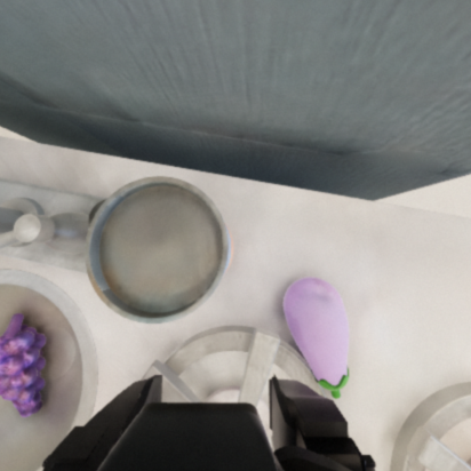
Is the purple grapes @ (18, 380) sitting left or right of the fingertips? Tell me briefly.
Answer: Hmm, left.
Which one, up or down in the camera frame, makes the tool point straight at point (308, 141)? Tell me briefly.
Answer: Looks like up.
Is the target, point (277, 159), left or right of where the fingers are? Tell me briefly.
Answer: Right for point (277, 159).
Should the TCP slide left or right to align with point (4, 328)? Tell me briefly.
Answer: The answer is left.
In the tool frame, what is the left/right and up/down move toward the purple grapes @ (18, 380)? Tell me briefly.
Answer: Go 16.9 cm to the left and 4.3 cm down.
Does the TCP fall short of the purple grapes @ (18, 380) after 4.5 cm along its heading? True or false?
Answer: True
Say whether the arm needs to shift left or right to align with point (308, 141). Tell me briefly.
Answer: Easy: right.
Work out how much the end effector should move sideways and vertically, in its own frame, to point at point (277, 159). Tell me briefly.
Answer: It's 6.3 cm to the right and 17.0 cm up.
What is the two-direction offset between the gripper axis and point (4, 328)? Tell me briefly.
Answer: Move 20.9 cm to the left and 1.2 cm down.
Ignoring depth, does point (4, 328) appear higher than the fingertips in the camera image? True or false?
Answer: True.
